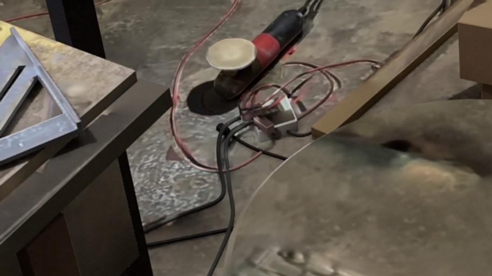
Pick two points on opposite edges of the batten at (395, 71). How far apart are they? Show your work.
Physical span: about 5.0 cm
Edge pixels: (387, 61), (403, 79)
Span in the image = sqrt((403 - 387)^2 + (79 - 61)^2) = 24 px
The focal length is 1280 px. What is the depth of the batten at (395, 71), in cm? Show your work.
Distance = focal length * physical span / span in the image = 1280 * 5.0 / 24 = 266.7 cm
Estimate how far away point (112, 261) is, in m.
1.374
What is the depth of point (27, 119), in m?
1.206
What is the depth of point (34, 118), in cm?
120.6
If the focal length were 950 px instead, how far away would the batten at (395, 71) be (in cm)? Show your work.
Distance = focal length * physical span / span in the image = 950 * 5.0 / 24 = 197.9 cm
